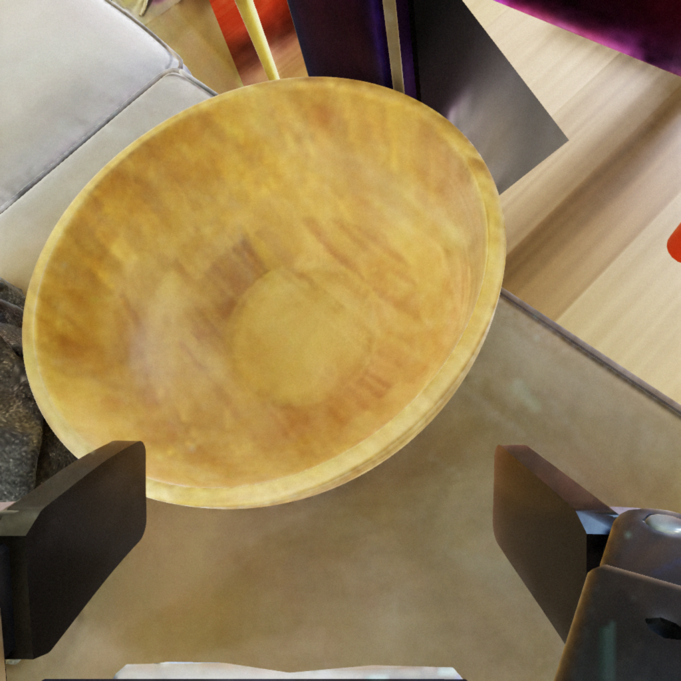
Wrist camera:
Say the depth of the wooden bowl @ (366, 213). I need it in millimetres. Just the number.
357
How far from the camera would you say the surface at (291, 482) is in millimetres? Just the number.
200
What is the distance between the camera and the surface at (456, 375) in millimetres? Just the number.
200
Can you tell me which is farther away, the surface at (586, 143) or the surface at (359, 490)?
surface at (586, 143)
